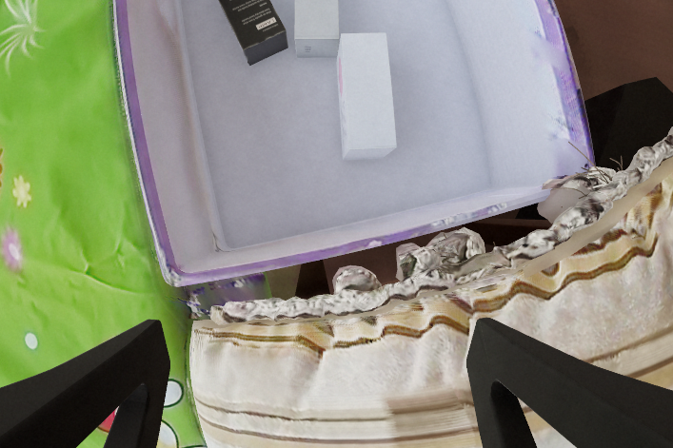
(1) From the tips of the fingers, how far is it to the black carton at pixel (241, 13)? Use a full sentence.
Solution: The separation between the fingertips and the black carton at pixel (241, 13) measures 30cm.
(2) From the tips of the fingers, how far forward along the approach axis is the tall carton at pixel (320, 9)? Use a full sentence.
Solution: The forward distance from the fingertips along the gripper's pointing direction to the tall carton at pixel (320, 9) is 27cm.
(3) wrist view, how much up or down to line the jaws with the tall carton at pixel (320, 9)? Use a full sentence.
Solution: The up/down offset of the tall carton at pixel (320, 9) from the tool axis, in the gripper frame, is 8cm up.
(4) Starting from the current fingertip position, how should the arm move in the gripper frame to reach the large white carton at pixel (370, 72)? Use a full sentence.
Solution: The three-part move needed to put the fingertips on the large white carton at pixel (370, 72) is 4cm to the right, 3cm up and 23cm forward.
(5) how far is the spot at pixel (410, 317) off the gripper centerline, left or right? Use a full sentence.
Solution: With respect to the gripper tips, the lateral displacement of the spot at pixel (410, 317) is 4cm to the right.
